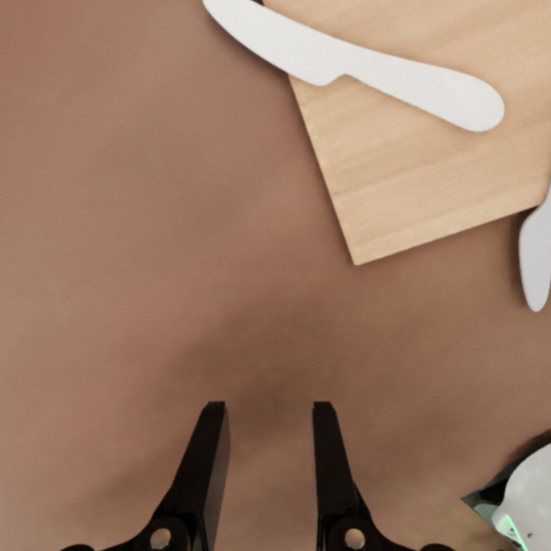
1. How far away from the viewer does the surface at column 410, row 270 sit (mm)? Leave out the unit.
287
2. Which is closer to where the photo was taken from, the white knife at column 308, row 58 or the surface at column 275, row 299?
white knife at column 308, row 58
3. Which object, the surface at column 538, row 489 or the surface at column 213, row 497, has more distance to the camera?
surface at column 538, row 489
